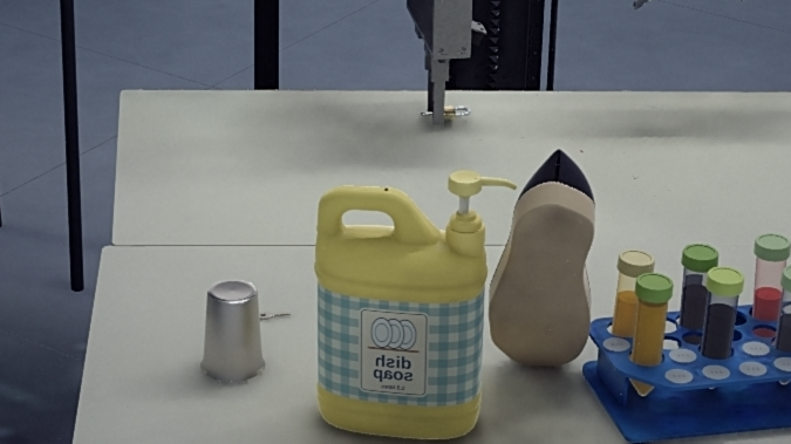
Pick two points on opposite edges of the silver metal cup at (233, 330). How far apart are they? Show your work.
True size ≈ 5.0 cm
Endpoints: (205, 330), (259, 330)
Size in the image = 259 - 205 = 54 px
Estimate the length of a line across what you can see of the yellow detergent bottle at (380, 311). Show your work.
True size ≈ 14.5 cm
Endpoints: (317, 308), (483, 316)
Size in the image = √((483 - 317)² + (316 - 308)²) = 166 px
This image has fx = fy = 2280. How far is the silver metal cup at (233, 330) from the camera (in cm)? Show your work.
Distance from the camera = focal length × true size / size in the image = 2280 × 5.0 / 54 = 211.1 cm
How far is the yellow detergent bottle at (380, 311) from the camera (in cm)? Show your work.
Distance from the camera = focal length × true size / size in the image = 2280 × 14.5 / 166 = 199.2 cm
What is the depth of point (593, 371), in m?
2.13
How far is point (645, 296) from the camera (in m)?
2.03
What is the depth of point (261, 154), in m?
2.55
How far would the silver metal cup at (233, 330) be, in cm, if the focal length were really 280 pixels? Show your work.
Distance from the camera = focal length × true size / size in the image = 280 × 5.0 / 54 = 25.9 cm
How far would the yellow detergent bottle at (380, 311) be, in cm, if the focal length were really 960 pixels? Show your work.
Distance from the camera = focal length × true size / size in the image = 960 × 14.5 / 166 = 83.9 cm
